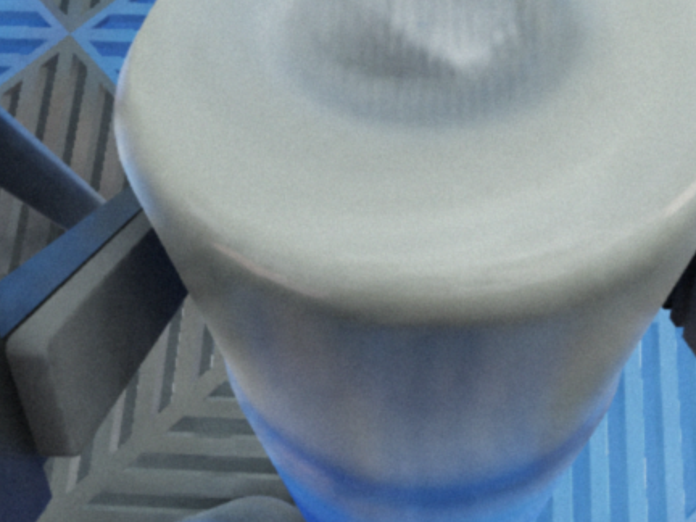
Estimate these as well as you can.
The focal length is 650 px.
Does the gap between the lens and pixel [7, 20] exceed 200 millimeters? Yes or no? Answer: Yes.
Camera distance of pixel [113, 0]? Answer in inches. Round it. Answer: Approximately 15 inches.
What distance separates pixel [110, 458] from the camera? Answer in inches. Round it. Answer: Approximately 12 inches.
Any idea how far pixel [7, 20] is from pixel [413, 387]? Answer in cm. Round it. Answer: Approximately 41 centimeters.
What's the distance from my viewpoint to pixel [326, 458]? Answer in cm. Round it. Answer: Approximately 8 centimeters.
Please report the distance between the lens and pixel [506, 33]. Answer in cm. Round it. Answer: Approximately 6 centimeters.
